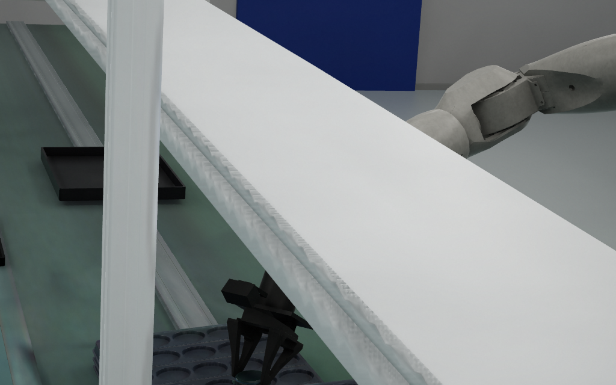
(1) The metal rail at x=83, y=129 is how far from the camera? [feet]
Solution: Approximately 12.5 feet.
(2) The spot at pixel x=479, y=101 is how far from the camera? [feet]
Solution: Approximately 7.1 feet.
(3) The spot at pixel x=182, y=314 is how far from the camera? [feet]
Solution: Approximately 7.9 feet.
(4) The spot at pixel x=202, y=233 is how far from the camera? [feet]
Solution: Approximately 9.6 feet.
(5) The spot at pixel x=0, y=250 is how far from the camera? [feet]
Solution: Approximately 8.8 feet.
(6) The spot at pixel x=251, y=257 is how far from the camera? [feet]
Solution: Approximately 9.1 feet.
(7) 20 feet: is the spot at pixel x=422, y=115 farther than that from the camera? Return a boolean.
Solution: False
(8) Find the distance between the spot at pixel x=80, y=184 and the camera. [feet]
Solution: 10.5 feet or so.
